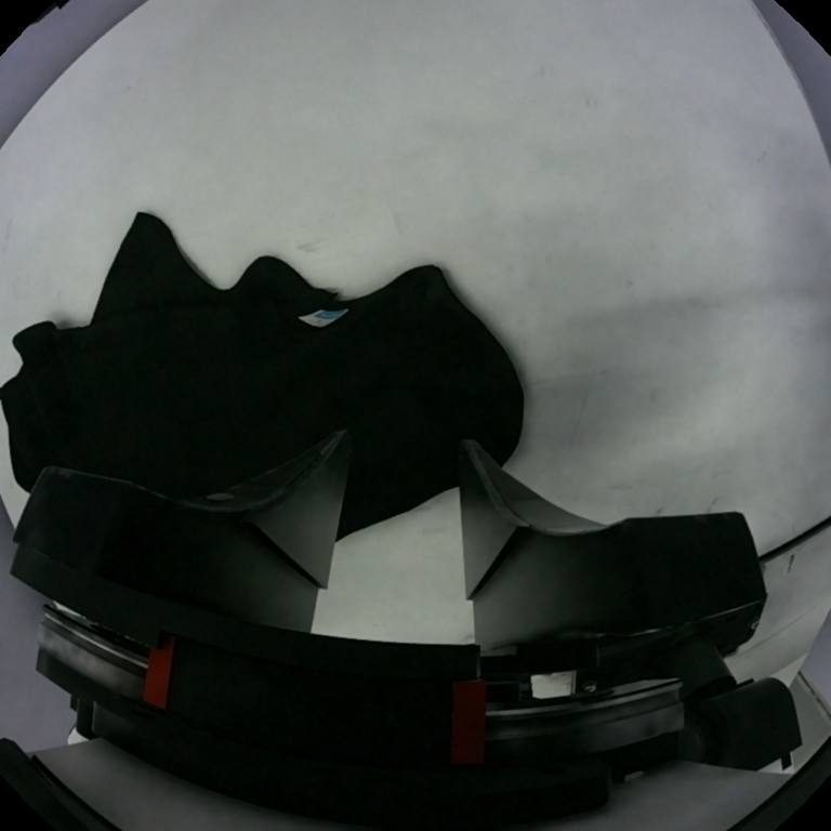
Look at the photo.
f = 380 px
Operator: For alignment with point x=559, y=320, is a left correction of the hand required? Return a boolean.
Robot: False
Operator: For alignment with point x=322, y=64, is a left correction of the hand required? Return a boolean.
Robot: True
Operator: For alignment with point x=779, y=438, is a left correction of the hand required? Return a boolean.
Robot: False
